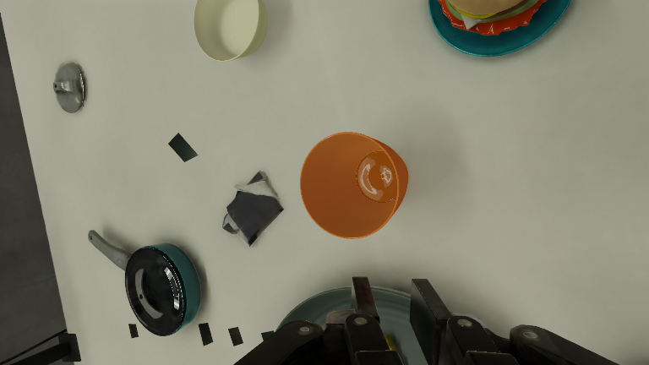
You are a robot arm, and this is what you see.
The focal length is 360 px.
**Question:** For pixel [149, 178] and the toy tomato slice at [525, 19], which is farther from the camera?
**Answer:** pixel [149, 178]

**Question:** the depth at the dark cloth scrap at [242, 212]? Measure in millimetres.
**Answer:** 406

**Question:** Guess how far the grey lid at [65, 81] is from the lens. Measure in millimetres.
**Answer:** 517

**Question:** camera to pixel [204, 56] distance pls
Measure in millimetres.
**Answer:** 414

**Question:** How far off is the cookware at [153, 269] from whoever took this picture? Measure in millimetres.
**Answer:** 440

